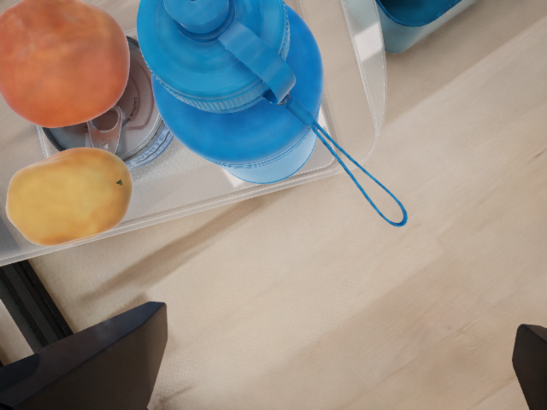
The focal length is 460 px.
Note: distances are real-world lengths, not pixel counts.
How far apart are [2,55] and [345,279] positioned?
0.786 feet

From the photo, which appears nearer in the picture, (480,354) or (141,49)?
(141,49)

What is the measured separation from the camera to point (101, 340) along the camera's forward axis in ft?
0.271

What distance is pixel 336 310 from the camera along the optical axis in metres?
0.315

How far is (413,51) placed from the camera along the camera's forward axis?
316mm

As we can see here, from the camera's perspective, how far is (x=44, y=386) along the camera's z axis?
0.212 feet

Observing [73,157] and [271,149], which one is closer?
[271,149]

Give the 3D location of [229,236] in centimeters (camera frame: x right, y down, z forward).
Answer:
(-3.1, 2.2, 32.2)

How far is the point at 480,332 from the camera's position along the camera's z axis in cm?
30.7

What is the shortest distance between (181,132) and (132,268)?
17.1cm

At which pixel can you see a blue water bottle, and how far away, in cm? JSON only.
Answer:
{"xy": [267, 147], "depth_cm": 18.5}

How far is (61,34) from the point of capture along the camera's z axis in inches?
9.00

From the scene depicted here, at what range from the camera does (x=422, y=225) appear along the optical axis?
1.025 feet

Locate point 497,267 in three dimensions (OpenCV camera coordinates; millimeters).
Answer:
(150, 42, 308)

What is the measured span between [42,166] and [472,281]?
0.275 metres

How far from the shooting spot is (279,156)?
0.667 ft

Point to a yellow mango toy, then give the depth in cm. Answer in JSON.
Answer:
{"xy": [80, 192], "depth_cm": 24.6}

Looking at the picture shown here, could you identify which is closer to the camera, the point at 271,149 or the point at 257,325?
the point at 271,149

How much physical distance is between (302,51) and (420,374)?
0.234 meters
